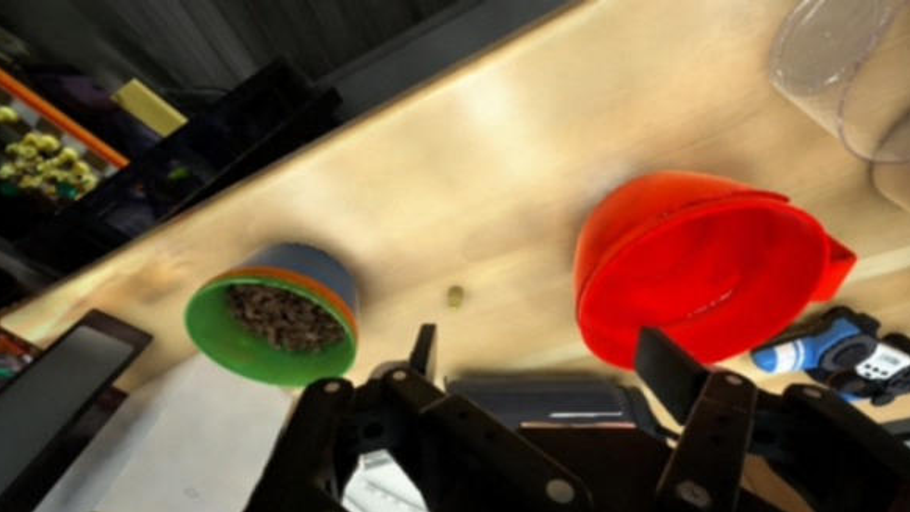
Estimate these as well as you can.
(1) Say whether the multicolored bowl at x=287, y=274 is left of the gripper. Reply YES or NO.
Solution: YES.
(2) Relative to the TCP, is the blue bowl at x=304, y=259 off to the right? Reply YES or NO.
Solution: NO.
(3) Is the green bowl at x=216, y=328 left or right of the gripper, and by how much in meters? Digits only. Use signs: + is right.
Solution: -0.227
(4) Given the gripper's current pointing direction, how far ahead of the fingertips is the green bowl at x=216, y=328 in meters? Digits only.
Solution: 0.102
(5) Along the approach direction, how far must the gripper still advance to reach the multicolored bowl at x=287, y=274 in meters? Digits only.
Solution: 0.075
(6) Where is the red container at x=663, y=256 relative to my fingertips, in my own frame in meters? Digits only. Positive means right and down and forward.
Solution: 0.103, -0.013, 0.085
(7) Is the spot at pixel x=758, y=296 sitting left or right of the fingertips?
Solution: right
(8) Where's the spot at pixel x=414, y=100 relative to you, gripper frame, all three ways in meters? Digits only. Use signs: + is right and down and forward.
Solution: -0.063, -0.109, 0.091
